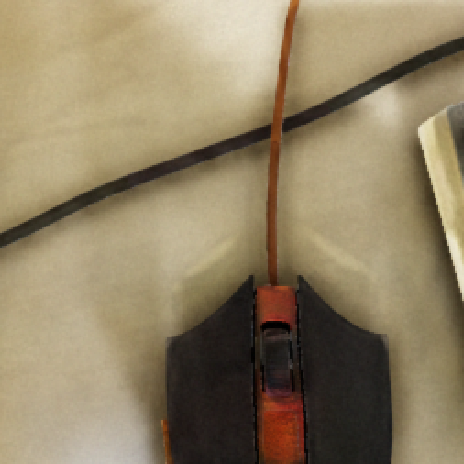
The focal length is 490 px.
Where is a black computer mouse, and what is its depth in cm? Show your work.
Location: (263, 419)
Edge pixels: (163, 441), (392, 434)
Apparent span = sqrt((392 - 163)^2 + (441 - 434)^2) = 229 px
Physical span: about 6.5 cm
Distance = focal length * physical span / apparent span = 490 * 6.5 / 229 = 13.9 cm
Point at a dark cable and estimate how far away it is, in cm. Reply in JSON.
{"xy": [202, 156], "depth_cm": 16.5}
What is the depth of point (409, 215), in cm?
16.9
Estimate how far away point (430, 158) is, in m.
0.161
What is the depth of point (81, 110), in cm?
17.2
